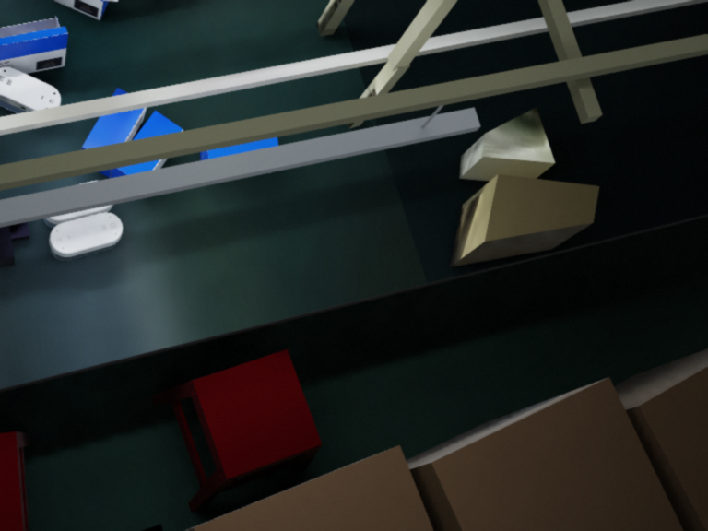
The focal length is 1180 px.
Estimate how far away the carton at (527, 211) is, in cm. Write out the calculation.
Physical size ≈ 37.8 cm
Edge pixels: (459, 223), (597, 199)
Size in the image = √((597 - 459)² + (223 - 199)²) = 140 px
Distance from the camera = focal length · physical size / size in the image = 1180 · 37.8 / 140 = 318.6 cm
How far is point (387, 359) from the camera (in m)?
3.92
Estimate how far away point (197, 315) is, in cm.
301.0
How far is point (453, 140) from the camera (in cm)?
334.8
